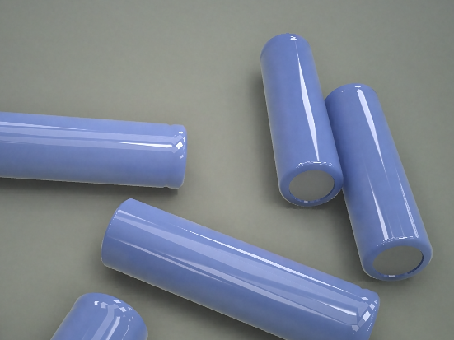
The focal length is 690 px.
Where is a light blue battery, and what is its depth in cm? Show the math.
Location: (293, 76)
Edge pixels: (270, 126), (326, 112)
Apparent span = sqrt((326 - 270)**2 + (126 - 112)**2) = 58 px
Actual span ~ 1.7 cm
Distance = focal length * actual span / apparent span = 690 * 1.7 / 58 = 20.2 cm
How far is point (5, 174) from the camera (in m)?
0.18
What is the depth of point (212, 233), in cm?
16.4
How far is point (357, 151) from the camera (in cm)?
19.4
